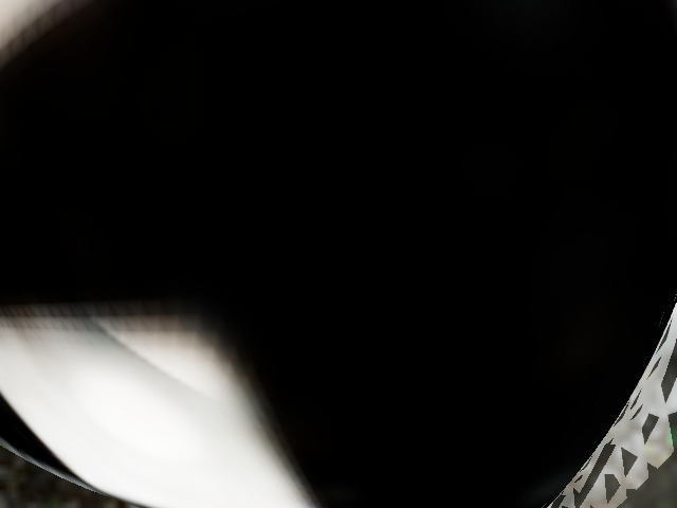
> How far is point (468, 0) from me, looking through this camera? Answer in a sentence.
The picture puts point (468, 0) at a depth of 218 mm.
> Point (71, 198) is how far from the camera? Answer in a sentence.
From where the picture was taken, point (71, 198) is about 318 mm away.
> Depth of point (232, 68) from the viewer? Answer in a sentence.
The range from the camera to point (232, 68) is 256 mm.
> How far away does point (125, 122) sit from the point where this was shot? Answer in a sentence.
Point (125, 122) is at a depth of 278 mm.
